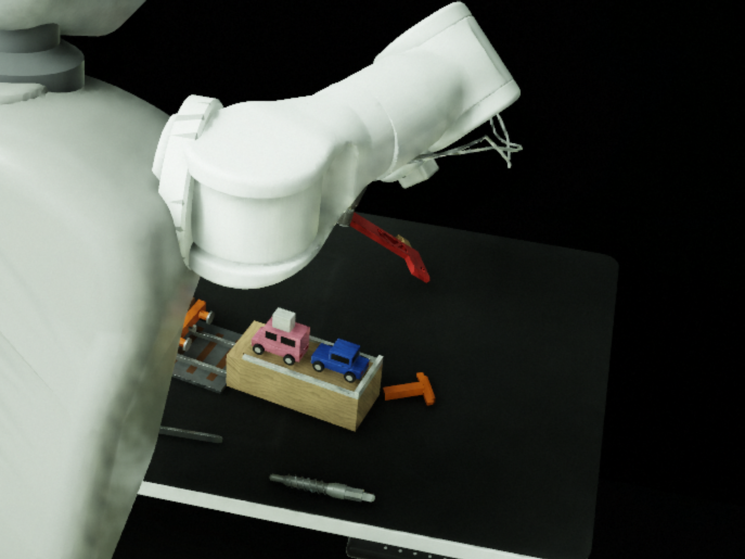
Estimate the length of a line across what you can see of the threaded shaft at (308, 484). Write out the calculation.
Actual span ≈ 12.5 cm
Edges: (270, 477), (375, 498)
Apparent span = √((375 - 270)² + (498 - 477)²) = 107 px
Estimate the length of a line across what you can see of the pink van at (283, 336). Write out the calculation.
Actual span ≈ 6.6 cm
Edges: (260, 328), (309, 345)
Apparent span = √((309 - 260)² + (345 - 328)²) = 52 px
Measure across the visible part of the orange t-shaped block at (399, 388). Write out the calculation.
Actual span ≈ 6.2 cm
Edges: (382, 388), (431, 388)
Apparent span = 431 - 382 = 49 px
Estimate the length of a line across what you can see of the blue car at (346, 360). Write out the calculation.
Actual span ≈ 6.8 cm
Edges: (315, 350), (367, 368)
Apparent span = √((367 - 315)² + (368 - 350)²) = 55 px
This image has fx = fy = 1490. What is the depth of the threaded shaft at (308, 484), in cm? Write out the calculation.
Distance from the camera = focal length · actual span / apparent span = 1490 · 12.5 / 107 = 174.1 cm
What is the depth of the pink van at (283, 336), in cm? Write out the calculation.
Distance from the camera = focal length · actual span / apparent span = 1490 · 6.6 / 52 = 189.1 cm
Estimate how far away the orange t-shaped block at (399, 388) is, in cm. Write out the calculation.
Distance from the camera = focal length · actual span / apparent span = 1490 · 6.2 / 49 = 188.5 cm
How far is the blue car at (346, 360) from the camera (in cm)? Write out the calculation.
Distance from the camera = focal length · actual span / apparent span = 1490 · 6.8 / 55 = 184.2 cm
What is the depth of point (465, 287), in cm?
205.5
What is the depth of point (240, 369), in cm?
184.4
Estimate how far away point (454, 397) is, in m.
1.878
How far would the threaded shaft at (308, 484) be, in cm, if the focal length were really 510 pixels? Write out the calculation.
Distance from the camera = focal length · actual span / apparent span = 510 · 12.5 / 107 = 59.6 cm
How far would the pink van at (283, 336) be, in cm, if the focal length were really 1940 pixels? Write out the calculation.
Distance from the camera = focal length · actual span / apparent span = 1940 · 6.6 / 52 = 246.2 cm
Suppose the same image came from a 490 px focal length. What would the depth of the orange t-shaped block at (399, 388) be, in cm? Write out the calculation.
Distance from the camera = focal length · actual span / apparent span = 490 · 6.2 / 49 = 62.0 cm
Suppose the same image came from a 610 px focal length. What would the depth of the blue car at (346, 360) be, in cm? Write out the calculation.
Distance from the camera = focal length · actual span / apparent span = 610 · 6.8 / 55 = 75.4 cm
